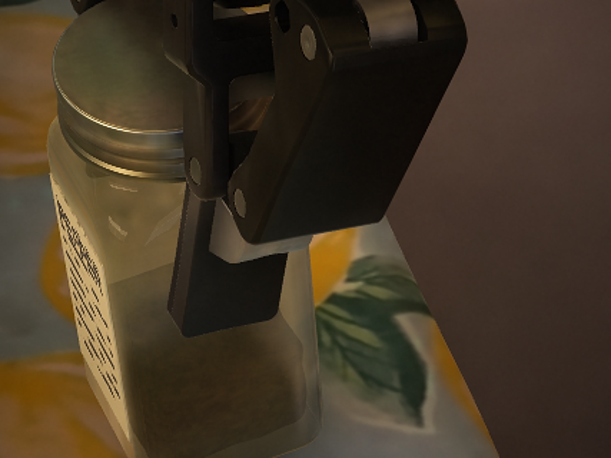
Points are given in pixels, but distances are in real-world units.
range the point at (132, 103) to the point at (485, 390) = 3.8 ft
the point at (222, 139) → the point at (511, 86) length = 4.5 ft
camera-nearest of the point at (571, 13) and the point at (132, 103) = The point at (132, 103)
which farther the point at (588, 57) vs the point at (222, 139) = The point at (588, 57)
